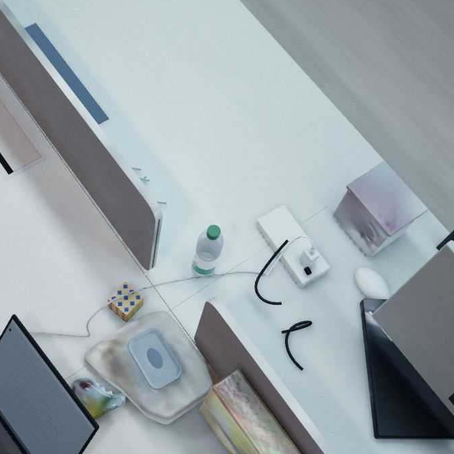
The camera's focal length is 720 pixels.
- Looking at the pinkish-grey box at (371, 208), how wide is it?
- 0.6 feet
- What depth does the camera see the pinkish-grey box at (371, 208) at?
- 5.5 feet
